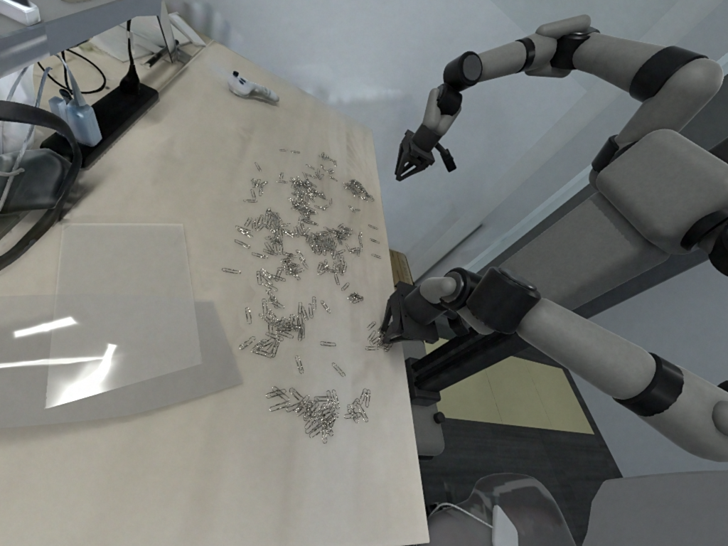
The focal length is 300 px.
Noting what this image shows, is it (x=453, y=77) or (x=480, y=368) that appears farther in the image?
(x=480, y=368)

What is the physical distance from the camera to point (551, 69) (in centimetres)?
70.5

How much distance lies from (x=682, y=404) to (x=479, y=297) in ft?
0.662

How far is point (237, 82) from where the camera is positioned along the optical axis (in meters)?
0.783

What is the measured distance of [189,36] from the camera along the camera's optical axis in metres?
0.849

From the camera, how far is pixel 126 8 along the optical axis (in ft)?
1.580

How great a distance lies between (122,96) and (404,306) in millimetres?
653

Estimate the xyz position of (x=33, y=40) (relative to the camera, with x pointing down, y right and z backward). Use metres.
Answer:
(-0.262, -0.372, -0.336)

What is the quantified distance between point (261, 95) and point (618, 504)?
1420 mm

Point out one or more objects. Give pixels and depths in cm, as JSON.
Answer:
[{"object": "translucent plastic sleeve", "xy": [51, 345], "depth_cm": 30.1}, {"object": "black power strip", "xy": [136, 95], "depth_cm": 58.1}, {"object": "black curved strap", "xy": [11, 111], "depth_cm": 30.5}]

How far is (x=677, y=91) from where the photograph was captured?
511 millimetres

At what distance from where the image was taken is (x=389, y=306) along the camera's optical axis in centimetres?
50.5

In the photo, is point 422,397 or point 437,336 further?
point 422,397

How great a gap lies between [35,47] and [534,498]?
1.292 meters

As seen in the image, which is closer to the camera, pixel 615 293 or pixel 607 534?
pixel 615 293

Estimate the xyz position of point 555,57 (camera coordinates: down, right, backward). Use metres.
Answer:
(-0.496, 0.440, -0.684)

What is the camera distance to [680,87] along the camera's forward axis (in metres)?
0.506

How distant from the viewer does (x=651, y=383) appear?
289 mm
